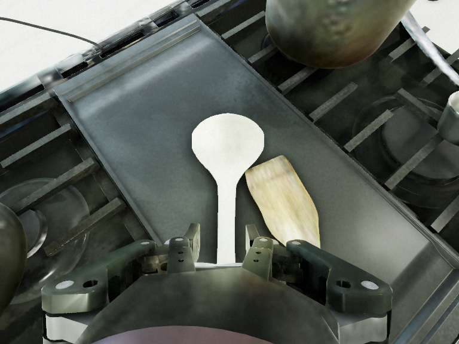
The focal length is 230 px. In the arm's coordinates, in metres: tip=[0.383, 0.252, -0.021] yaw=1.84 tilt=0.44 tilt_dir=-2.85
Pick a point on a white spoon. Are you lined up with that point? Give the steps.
White spoon: at (239, 147)
Where the gripper would land: (224, 239)
Offset right in the image ≈ 0.016 m
Offset up in the image ≈ 0.107 m
Image right, in the arm's axes = (cos(yaw), sin(yaw)) = (cos(1.84), sin(1.84)) = (-0.266, 0.964)
Image up, in the arm's axes = (-sin(yaw), cos(yaw)) = (-0.964, -0.266)
Move = offset right * image right + offset up * image up = 0.016 * (-0.266, 0.964) + 0.107 * (-0.964, -0.266) = (-0.107, -0.013) m
Goal = tip + move = (0.383, 0.252) + (-0.107, -0.013) = (0.276, 0.239) m
Distance to move = sqrt((-0.107)^2 + (-0.013)^2) = 0.108 m
Lined up (within 0.02 m)? 0.108 >= 0.02, so no
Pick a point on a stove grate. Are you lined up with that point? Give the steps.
Stove grate: at (66, 180)
Where the gripper would land: (224, 239)
Offset right in the image ≈ -0.180 m
Offset up in the image ≈ 0.065 m
Image right, in the arm's axes = (cos(yaw), sin(yaw)) = (cos(1.84), sin(1.84)) = (-0.266, 0.964)
Image up, in the arm's axes = (-sin(yaw), cos(yaw)) = (-0.964, -0.266)
Move = offset right * image right + offset up * image up = -0.180 * (-0.266, 0.964) + 0.065 * (-0.964, -0.266) = (-0.015, -0.191) m
Goal = tip + move = (0.383, 0.252) + (-0.015, -0.191) = (0.368, 0.061) m
Distance to move = sqrt((-0.015)^2 + (-0.191)^2) = 0.192 m
Lined up (within 0.02 m)? 0.192 >= 0.02, so no
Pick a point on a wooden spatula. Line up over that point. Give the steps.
Wooden spatula: at (280, 192)
Where the gripper would land: (224, 239)
Offset right in the image ≈ 0.060 m
Offset up in the image ≈ 0.051 m
Image right, in the arm's axes = (cos(yaw), sin(yaw)) = (cos(1.84), sin(1.84)) = (-0.266, 0.964)
Image up, in the arm's axes = (-sin(yaw), cos(yaw)) = (-0.964, -0.266)
Move = offset right * image right + offset up * image up = 0.060 * (-0.266, 0.964) + 0.051 * (-0.964, -0.266) = (-0.065, 0.044) m
Goal = tip + move = (0.383, 0.252) + (-0.065, 0.044) = (0.318, 0.296) m
Distance to move = sqrt((-0.065)^2 + 0.044^2) = 0.078 m
Already lined up (within 0.02 m)? 0.078 >= 0.02, so no
